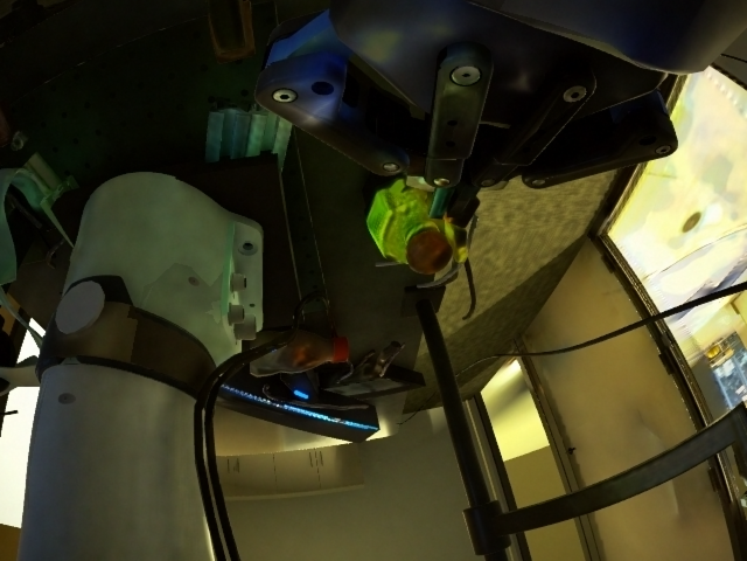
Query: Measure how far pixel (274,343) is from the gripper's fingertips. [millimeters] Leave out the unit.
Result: 152
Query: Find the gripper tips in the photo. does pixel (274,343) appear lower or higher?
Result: lower
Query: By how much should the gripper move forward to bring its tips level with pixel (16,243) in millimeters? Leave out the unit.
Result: 58
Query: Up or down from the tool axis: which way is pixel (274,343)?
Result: down
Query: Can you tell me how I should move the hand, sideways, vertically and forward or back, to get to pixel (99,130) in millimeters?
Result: left 250; up 84; forward 22
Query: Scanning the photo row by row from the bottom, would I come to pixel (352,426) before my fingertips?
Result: yes
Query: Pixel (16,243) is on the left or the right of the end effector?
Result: left
